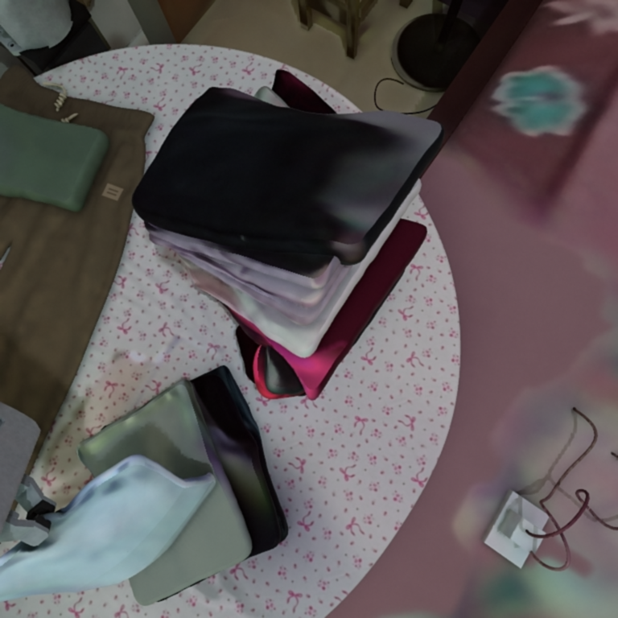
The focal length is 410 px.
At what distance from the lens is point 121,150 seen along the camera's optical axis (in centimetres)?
82.6

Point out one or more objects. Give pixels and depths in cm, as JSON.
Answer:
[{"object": "folded light blue shirt", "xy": [105, 547], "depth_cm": 45.2}, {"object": "folded black trousers", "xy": [218, 405], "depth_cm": 67.2}, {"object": "folded black sweater", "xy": [257, 154], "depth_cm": 54.7}, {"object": "charger", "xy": [509, 525], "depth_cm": 67.4}, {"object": "folded lilac shirt", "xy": [288, 289], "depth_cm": 52.4}]

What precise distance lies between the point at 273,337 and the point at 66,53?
33.75 inches

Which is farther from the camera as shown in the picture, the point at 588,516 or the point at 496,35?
the point at 496,35

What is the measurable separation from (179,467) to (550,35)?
1.155m

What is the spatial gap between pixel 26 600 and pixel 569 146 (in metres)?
1.310

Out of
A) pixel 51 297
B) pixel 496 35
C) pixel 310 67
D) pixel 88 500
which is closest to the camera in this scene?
pixel 88 500

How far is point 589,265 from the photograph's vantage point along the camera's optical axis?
79.6cm

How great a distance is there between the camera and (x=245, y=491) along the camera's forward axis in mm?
628

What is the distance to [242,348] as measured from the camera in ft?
2.210

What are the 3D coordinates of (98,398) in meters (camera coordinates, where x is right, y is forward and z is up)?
(-0.381, 0.741, -0.162)

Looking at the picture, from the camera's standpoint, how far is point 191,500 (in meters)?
0.529

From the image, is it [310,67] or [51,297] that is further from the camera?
[310,67]

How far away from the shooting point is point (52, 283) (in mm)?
785

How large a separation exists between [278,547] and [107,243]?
0.633 metres

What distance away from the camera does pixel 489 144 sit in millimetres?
860

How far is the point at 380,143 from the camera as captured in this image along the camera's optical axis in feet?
1.720

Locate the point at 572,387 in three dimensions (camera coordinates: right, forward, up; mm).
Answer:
(485, 753, -145)
